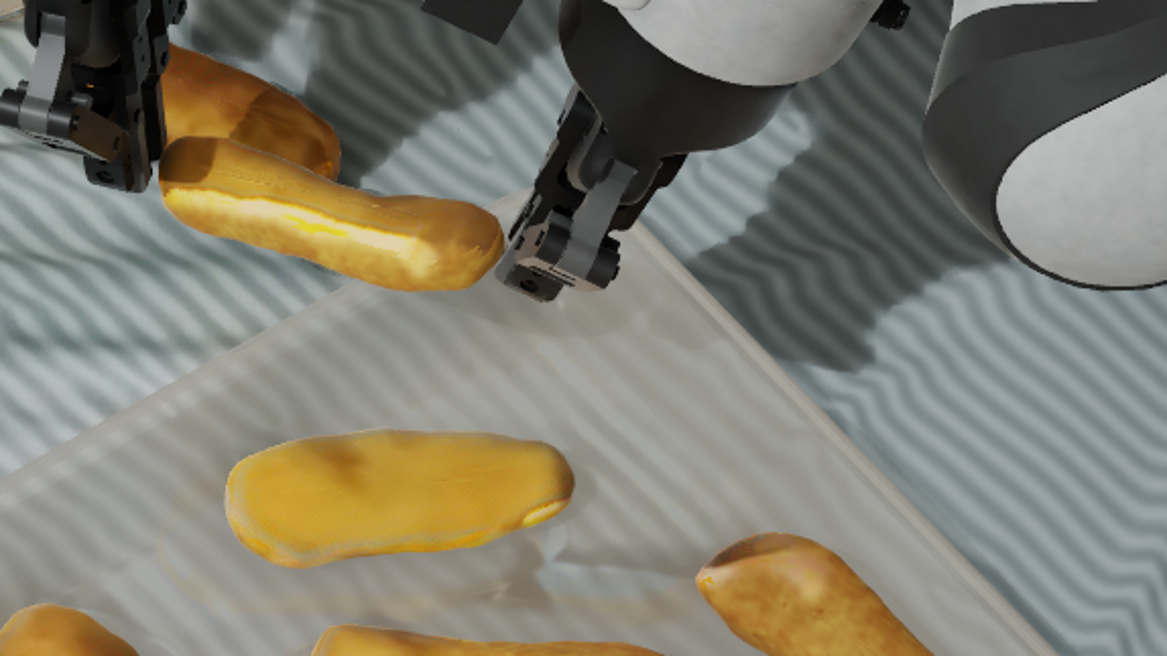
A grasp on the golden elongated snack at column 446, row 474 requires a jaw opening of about 0.04m.
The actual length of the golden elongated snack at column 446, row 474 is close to 0.12m.
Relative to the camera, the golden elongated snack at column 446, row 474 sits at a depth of 1.35m.
